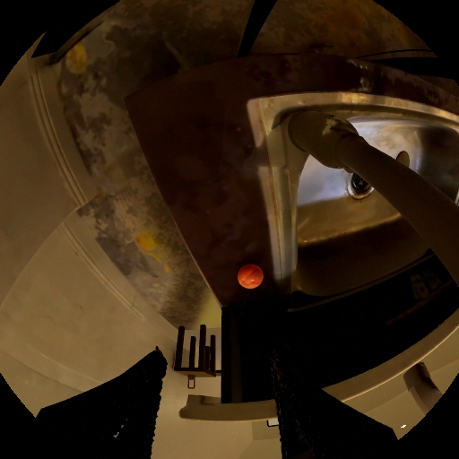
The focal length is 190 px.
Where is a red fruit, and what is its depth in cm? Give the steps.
Position in the image: (246, 275)
Opposite edges: (237, 276), (263, 276)
Span in the image = 263 - 237 = 26 px
True span ~ 3.9 cm
Distance = focal length * true span / span in the image = 190 * 3.9 / 26 = 28.5 cm
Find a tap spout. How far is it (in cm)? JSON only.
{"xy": [332, 133], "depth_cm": 10.8}
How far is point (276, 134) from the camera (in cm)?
17.3
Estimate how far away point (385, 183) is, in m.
0.064
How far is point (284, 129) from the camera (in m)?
0.176
